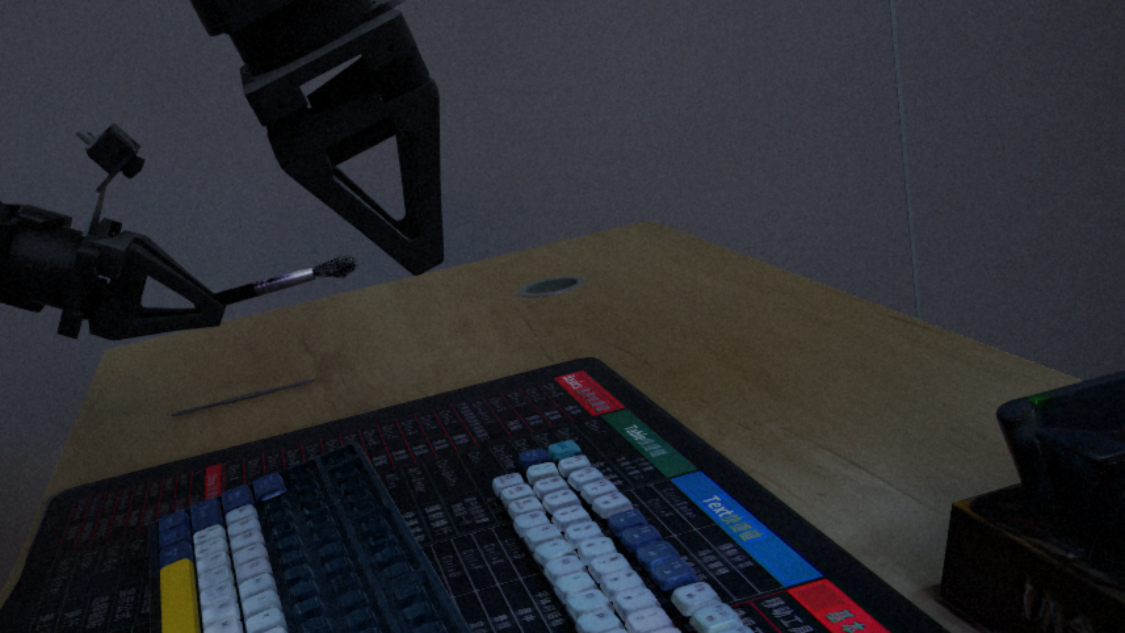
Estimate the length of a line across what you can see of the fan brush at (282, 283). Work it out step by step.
True size ≈ 10.3 cm
Endpoints: (219, 302), (356, 262)
Apparent size = √((356 − 219)² + (302 − 262)²) = 143 px
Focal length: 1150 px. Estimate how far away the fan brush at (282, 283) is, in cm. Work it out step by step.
Depth = focal length × true size ÷ apparent size = 1150 × 10.3 ÷ 143 = 82.8 cm
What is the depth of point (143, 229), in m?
1.512
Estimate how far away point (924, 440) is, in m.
0.596
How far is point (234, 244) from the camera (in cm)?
154.0
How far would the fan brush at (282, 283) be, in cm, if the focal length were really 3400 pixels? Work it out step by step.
Depth = focal length × true size ÷ apparent size = 3400 × 10.3 ÷ 143 = 244.9 cm
